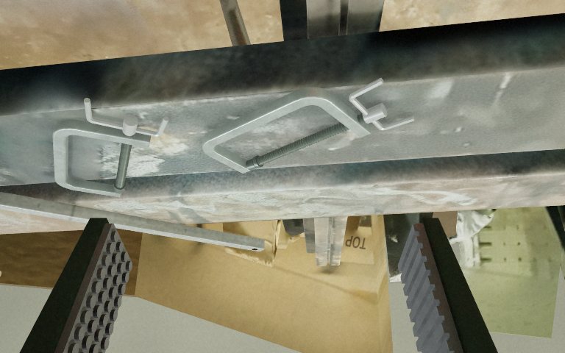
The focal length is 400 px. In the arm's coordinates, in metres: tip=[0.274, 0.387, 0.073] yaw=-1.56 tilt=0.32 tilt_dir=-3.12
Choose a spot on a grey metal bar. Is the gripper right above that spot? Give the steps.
Grey metal bar: at (65, 210)
Going straight down, the gripper lands: above the image
Offset right in the image ~ -0.206 m
Offset up in the image ~ -0.240 m
Image right, in the arm's axes = (cos(yaw), sin(yaw)) = (cos(-1.56), sin(-1.56)) = (0.011, -1.000)
Image up, in the arm's axes = (-sin(yaw), cos(yaw)) = (1.000, 0.011)
Move = offset right * image right + offset up * image up = -0.206 * (0.011, -1.000) + (-0.240) * (1.000, 0.011) = (-0.242, 0.203) m
Target = tip + move = (0.274, 0.387) + (-0.242, 0.203) = (0.032, 0.590) m
Length of the move = sqrt((-0.242)**2 + 0.203**2) = 0.316 m
Lined up (within 0.02 m)? 0.316 >= 0.02, so no
